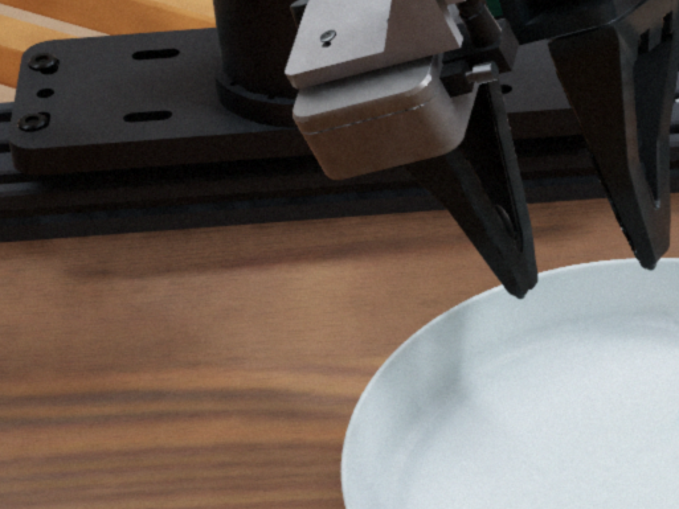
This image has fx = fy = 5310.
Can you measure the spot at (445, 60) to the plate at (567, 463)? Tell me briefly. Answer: Somewhere around 18 cm.
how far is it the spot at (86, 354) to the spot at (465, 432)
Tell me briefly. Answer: roughly 16 cm
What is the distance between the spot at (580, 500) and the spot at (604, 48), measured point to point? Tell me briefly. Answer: About 15 cm.
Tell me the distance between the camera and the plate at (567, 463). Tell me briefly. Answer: Approximately 154 cm.
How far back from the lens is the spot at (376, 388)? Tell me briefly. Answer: I'd say 154 cm.
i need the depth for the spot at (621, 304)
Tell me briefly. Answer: 159 cm, roughly.
